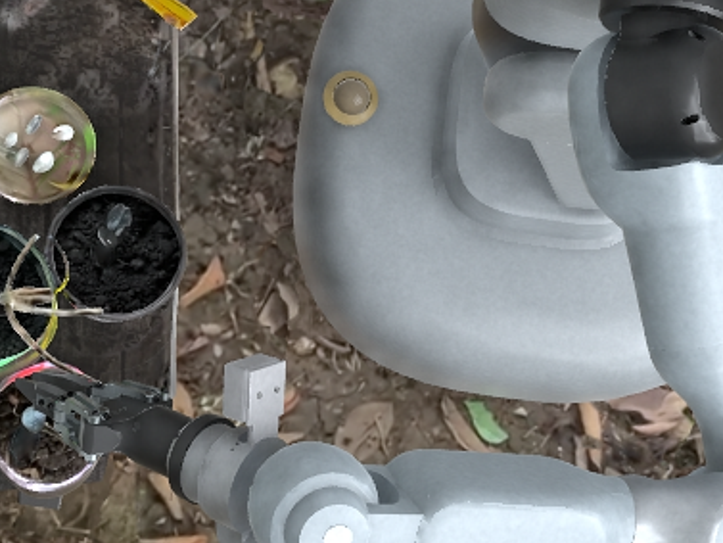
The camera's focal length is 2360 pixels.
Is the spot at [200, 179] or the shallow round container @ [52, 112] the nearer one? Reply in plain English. Of the spot at [200, 179] and the shallow round container @ [52, 112], the shallower in depth is the shallow round container @ [52, 112].
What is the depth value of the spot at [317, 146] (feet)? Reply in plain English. The depth of the spot at [317, 146] is 8.8ft.
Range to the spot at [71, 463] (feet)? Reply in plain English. The estimated depth of the spot at [71, 463] from the camera is 6.7ft.
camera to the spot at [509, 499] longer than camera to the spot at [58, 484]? no
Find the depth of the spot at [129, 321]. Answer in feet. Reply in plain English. From the lens, the spot at [129, 321] is about 7.1ft away.
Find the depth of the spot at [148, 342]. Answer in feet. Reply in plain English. The scene depth at the spot at [148, 342] is 7.1ft.
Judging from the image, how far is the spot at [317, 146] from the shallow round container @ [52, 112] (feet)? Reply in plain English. The estimated distance from the shallow round container @ [52, 112] to the spot at [317, 146] is 1.8ft.
